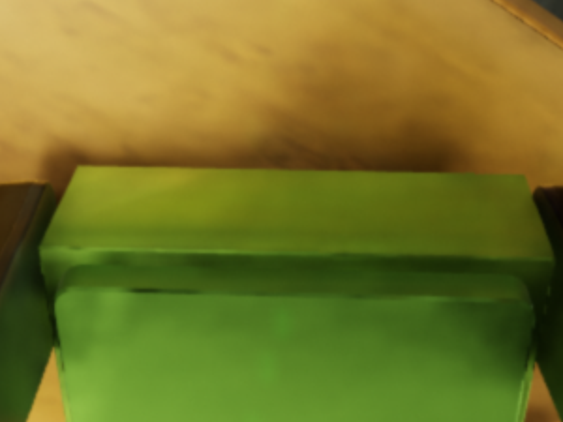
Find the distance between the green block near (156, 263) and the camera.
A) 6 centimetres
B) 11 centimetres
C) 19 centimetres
B)
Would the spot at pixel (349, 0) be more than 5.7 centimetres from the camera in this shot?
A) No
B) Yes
B)
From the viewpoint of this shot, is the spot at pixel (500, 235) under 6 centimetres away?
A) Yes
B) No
B)
